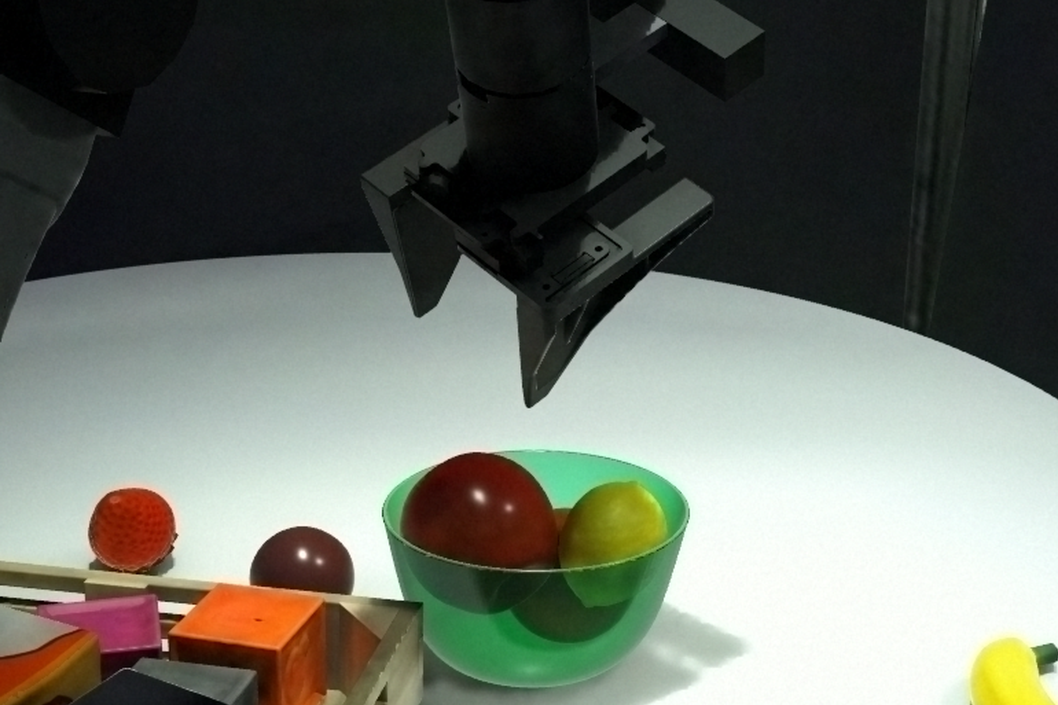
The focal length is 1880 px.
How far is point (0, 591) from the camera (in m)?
1.00
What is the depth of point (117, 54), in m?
0.47
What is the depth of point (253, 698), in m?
0.82
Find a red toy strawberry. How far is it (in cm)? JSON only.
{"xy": [127, 529], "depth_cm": 100.5}
